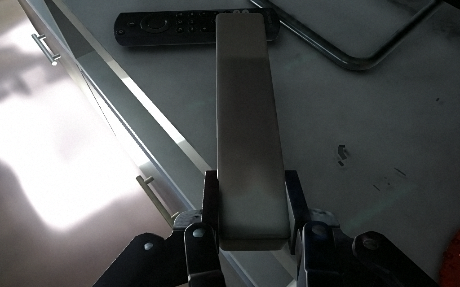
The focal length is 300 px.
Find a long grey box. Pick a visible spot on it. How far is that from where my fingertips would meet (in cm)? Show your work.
Where the fingertips would meet: at (250, 183), depth ≈ 16.4 cm
Long grey box: at (254, 156), depth ≈ 15.6 cm
Ahead = object depth − fingertip depth = 15.6 − 16.4 = -0.8 cm
Right of the fingertips ≈ 0.2 cm
Down from the fingertips ≈ -1.5 cm
Distance = √(ahead² + right² + down²) = √((-0.8)² + 0.2² + (-1.5)²) = 1.7 cm
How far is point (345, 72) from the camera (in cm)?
27.8
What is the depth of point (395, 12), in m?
0.33
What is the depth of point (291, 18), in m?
0.30
